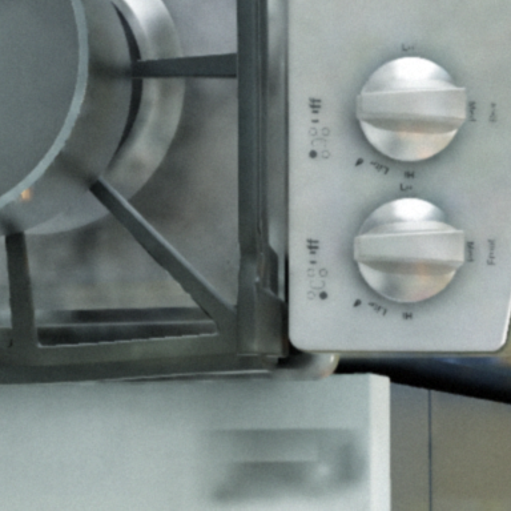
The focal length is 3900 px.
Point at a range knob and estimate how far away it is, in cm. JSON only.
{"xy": [414, 256], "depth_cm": 188.8}
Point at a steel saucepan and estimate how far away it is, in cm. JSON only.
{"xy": [13, 93], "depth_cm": 194.2}
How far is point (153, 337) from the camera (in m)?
1.969
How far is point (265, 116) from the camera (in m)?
1.925
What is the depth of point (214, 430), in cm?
195.1
